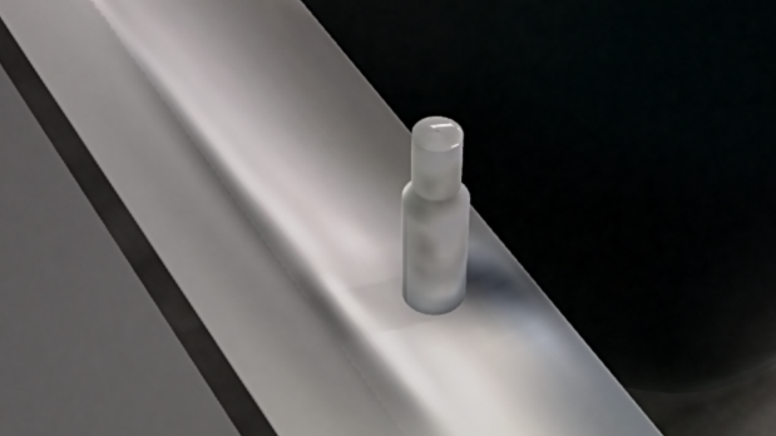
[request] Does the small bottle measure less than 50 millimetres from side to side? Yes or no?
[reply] Yes
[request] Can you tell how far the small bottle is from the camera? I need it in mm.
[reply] 789 millimetres
